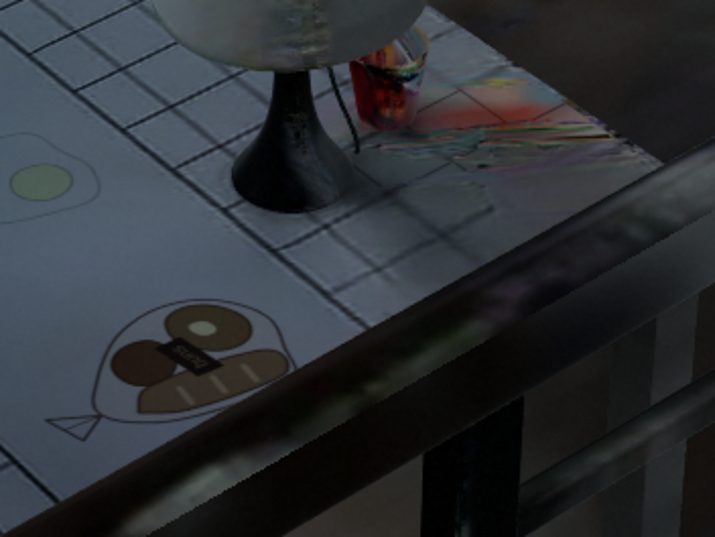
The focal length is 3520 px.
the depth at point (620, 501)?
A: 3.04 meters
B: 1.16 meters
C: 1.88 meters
A
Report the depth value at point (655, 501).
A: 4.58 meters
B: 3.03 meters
B
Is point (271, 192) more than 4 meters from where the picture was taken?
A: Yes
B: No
B
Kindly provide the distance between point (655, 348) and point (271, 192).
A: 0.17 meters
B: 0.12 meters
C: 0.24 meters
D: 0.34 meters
D
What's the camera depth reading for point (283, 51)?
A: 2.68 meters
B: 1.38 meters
A
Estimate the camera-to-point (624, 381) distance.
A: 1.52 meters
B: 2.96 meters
B
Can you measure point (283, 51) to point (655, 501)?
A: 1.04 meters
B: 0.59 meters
B
